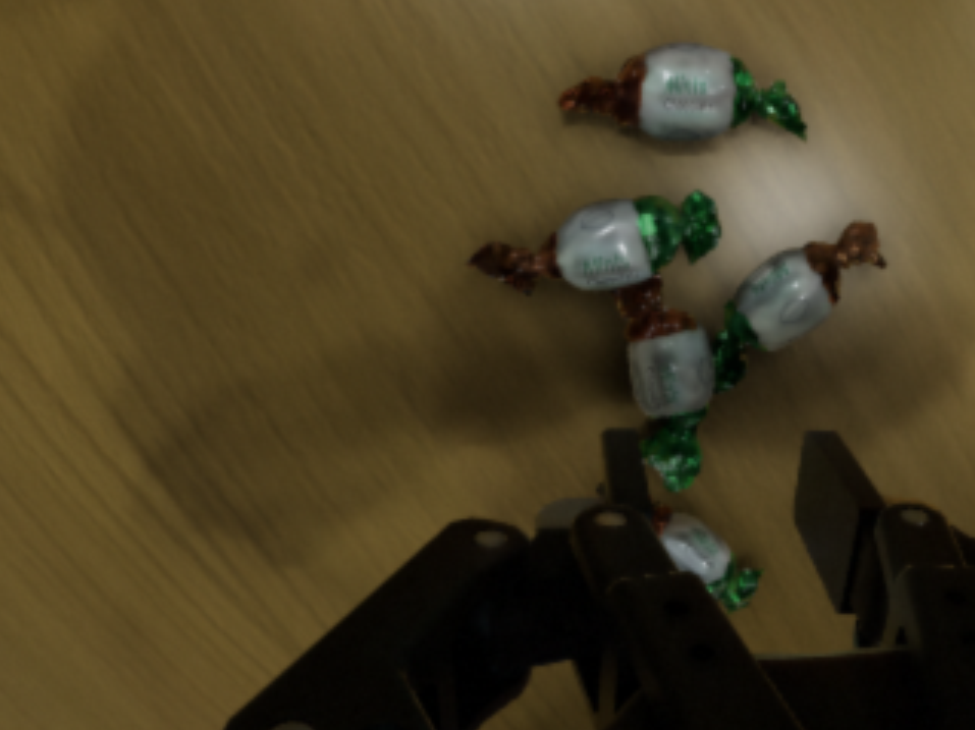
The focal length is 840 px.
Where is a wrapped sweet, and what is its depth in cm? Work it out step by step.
Pixel: (805, 282)
Opposite edges: (712, 350), (876, 233)
Size in pixels = √((876 - 712)² + (350 - 233)²) = 201 px
True size ≈ 5.1 cm
Depth = focal length · true size / size in pixels = 840 · 5.1 / 201 = 21.3 cm
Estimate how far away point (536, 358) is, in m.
0.220
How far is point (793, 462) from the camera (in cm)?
23.0
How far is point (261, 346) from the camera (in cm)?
21.8
